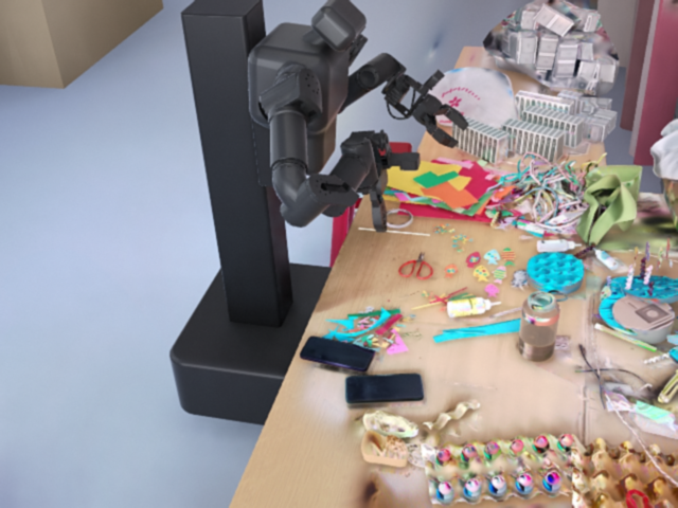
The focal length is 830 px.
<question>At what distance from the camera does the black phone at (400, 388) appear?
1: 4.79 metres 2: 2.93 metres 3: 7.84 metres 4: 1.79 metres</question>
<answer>4: 1.79 metres</answer>
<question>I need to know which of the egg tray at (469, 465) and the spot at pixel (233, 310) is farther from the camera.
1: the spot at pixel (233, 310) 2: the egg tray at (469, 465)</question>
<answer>1: the spot at pixel (233, 310)</answer>
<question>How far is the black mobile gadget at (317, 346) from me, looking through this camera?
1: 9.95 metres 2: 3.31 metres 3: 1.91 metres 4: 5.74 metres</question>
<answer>3: 1.91 metres</answer>
